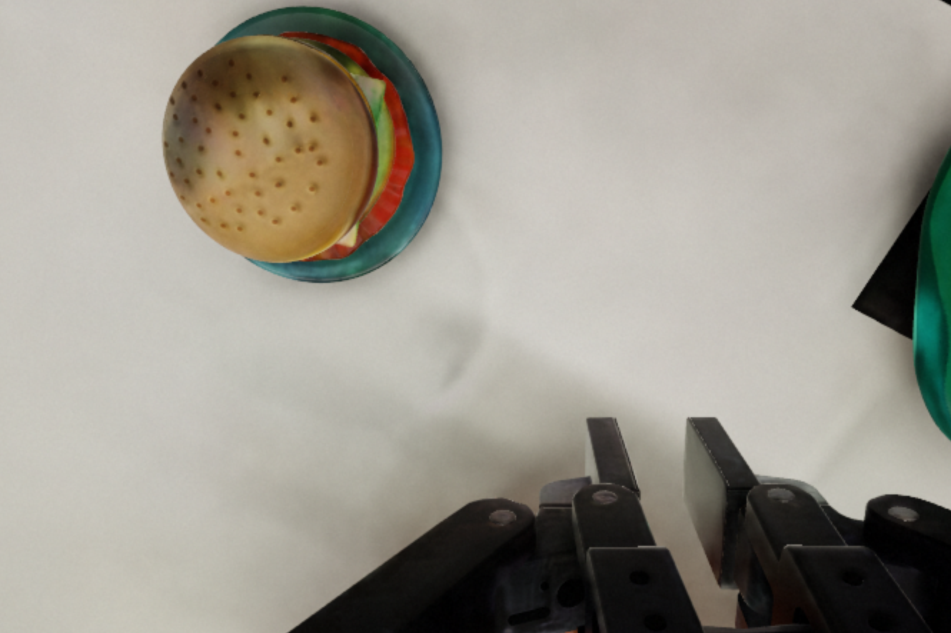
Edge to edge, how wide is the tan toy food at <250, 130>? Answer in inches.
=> Looks like 2.6 in.
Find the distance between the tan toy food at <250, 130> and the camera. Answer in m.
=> The tan toy food at <250, 130> sits about 0.210 m away.
